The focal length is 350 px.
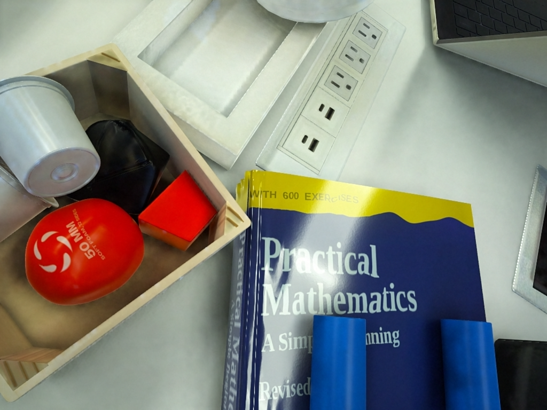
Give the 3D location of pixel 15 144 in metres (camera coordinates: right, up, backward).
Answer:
(-0.121, 0.028, -0.163)

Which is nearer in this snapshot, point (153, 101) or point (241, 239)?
point (153, 101)

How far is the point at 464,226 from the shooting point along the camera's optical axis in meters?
0.271

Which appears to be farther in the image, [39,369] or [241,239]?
[241,239]

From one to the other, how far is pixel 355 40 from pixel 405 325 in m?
0.273

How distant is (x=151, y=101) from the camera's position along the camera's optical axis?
198 millimetres

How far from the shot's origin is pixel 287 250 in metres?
0.217

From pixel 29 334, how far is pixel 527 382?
0.341 m

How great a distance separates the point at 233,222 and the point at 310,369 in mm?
96

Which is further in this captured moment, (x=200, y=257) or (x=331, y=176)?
(x=331, y=176)

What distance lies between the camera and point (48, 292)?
6.92 inches

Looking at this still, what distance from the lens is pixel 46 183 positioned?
176mm

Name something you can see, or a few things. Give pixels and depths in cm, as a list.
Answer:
- white power strip (321, 124): 30.8 cm
- plastic cup (33, 126): 16.5 cm
- blue cylinder (336, 366): 17.9 cm
- red foam toy (63, 260): 17.0 cm
- red block (171, 213): 20.4 cm

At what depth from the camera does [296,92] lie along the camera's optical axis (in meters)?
0.309

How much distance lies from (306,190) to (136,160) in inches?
4.22

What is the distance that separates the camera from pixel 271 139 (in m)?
0.287

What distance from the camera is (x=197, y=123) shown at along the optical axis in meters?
0.238

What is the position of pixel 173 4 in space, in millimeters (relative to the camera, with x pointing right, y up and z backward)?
(-73, 148, -258)
